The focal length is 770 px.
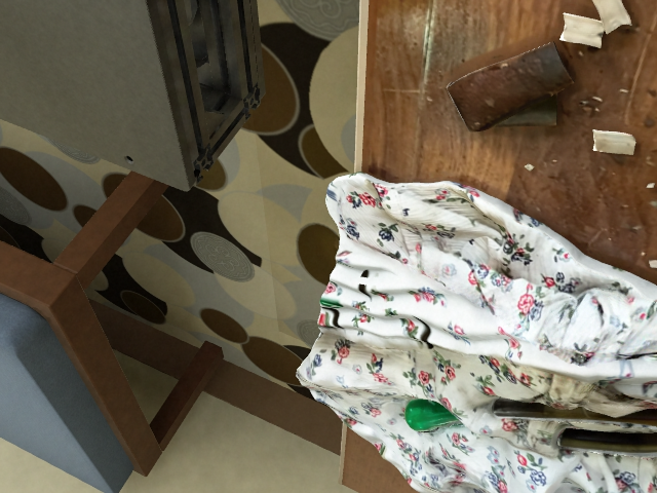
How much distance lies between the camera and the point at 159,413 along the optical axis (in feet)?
6.162

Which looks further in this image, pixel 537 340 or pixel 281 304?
pixel 281 304

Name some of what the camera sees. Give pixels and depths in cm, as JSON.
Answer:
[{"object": "curved cream-white fragment", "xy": [618, 139], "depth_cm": 34.8}]

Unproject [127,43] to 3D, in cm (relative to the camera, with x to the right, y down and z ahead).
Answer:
(-14.2, -14.3, 54.6)

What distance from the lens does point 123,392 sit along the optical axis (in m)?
1.560

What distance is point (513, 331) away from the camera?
42.9cm

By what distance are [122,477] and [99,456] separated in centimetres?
17.1

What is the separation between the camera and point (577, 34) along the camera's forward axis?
0.316 metres

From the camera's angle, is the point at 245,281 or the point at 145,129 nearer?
the point at 145,129

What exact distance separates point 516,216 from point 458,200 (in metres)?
0.035

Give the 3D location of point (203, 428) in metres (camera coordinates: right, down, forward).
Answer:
(-0.313, 0.457, 1.939)

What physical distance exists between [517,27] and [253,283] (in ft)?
4.419

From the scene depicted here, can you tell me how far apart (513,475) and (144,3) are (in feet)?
1.332

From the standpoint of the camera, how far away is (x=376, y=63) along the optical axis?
382mm

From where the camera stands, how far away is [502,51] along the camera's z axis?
342mm

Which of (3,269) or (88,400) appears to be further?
(88,400)

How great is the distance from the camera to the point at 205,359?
6.440 feet

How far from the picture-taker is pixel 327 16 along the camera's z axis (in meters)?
0.991
